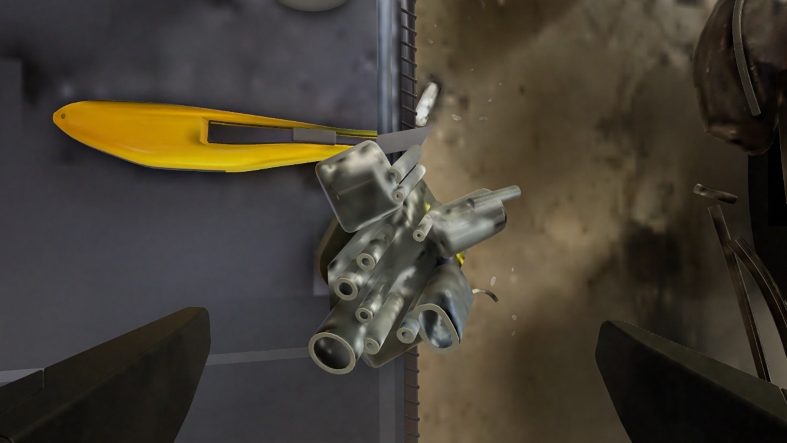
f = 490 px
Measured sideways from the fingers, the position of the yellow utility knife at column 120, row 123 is 4.0 inches to the left.
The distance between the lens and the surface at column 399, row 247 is 6.6 inches.
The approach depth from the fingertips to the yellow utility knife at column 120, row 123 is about 3.6 inches.
